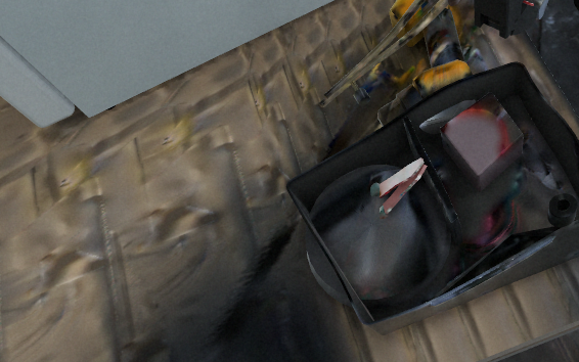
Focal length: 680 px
- What's the length of the vector from the black tray located at 511,215 to point 508,16, in inches? No need to be exact. Return JSON.
- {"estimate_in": 9}
- Compute the depth of the black tray located at 511,215 in camera coordinates. I need it in inches. No need to be exact. Return JSON.
- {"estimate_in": 30}
- Along the viewing direction, how far away is point 81,5, in inches? No need to be exact. Return JSON.
- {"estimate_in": 33}
